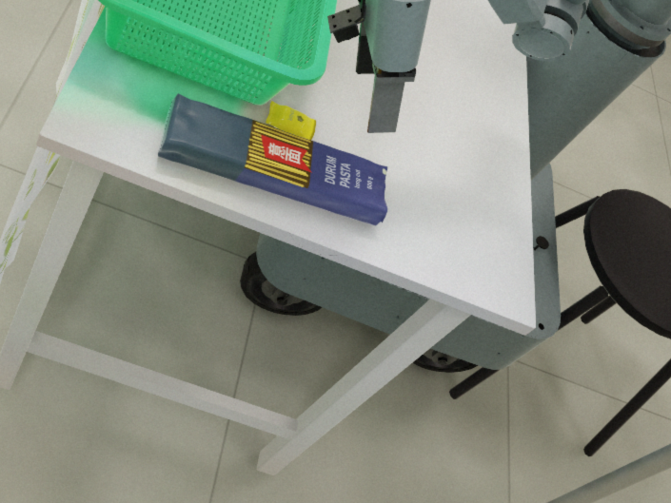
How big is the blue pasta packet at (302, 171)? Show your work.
Actual size: about 26.0 cm
Edge pixels: (164, 123), (385, 200)
Apparent size = sqrt((385 - 164)^2 + (200 - 123)^2) = 234 px
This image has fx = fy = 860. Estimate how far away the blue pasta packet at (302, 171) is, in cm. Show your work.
Distance = focal length * actual size / apparent size = 860 * 26.0 / 234 = 95.6 cm
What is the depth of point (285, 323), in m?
1.734
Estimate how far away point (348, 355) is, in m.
1.754
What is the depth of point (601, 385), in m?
1.997
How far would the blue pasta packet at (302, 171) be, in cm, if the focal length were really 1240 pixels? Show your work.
Distance = focal length * actual size / apparent size = 1240 * 26.0 / 234 = 137.8 cm
